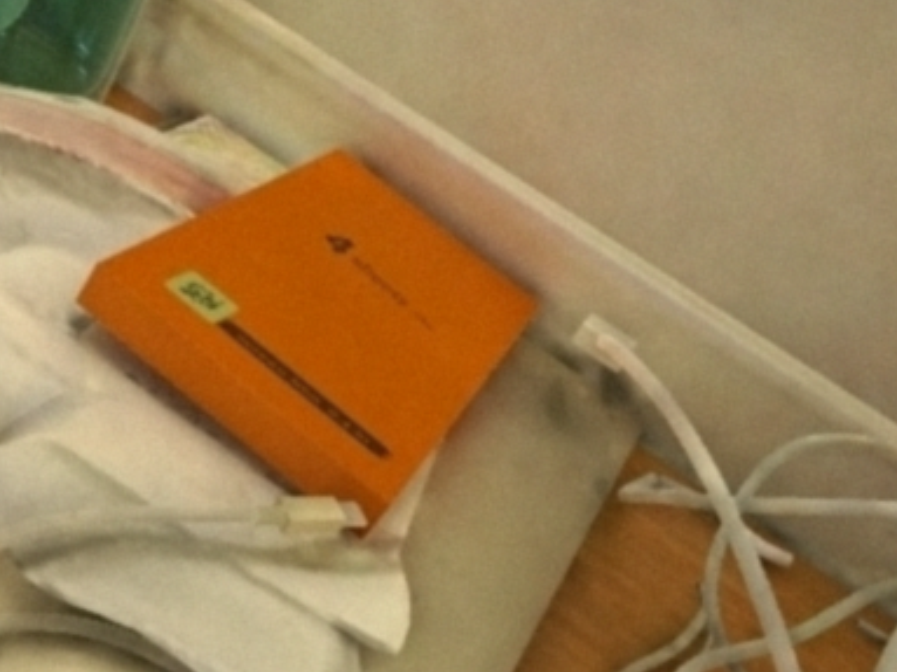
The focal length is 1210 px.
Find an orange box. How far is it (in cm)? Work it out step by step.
Pixel: (326, 336)
Opposite edges: (194, 217), (452, 423)
Size in pixels = sqrt((452 - 194)^2 + (423 - 217)^2) = 330 px
Real size: about 9.5 cm
Depth = focal length * real size / size in pixels = 1210 * 9.5 / 330 = 34.8 cm
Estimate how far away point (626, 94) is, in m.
0.428
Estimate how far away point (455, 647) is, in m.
0.296
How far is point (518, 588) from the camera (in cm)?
32.6
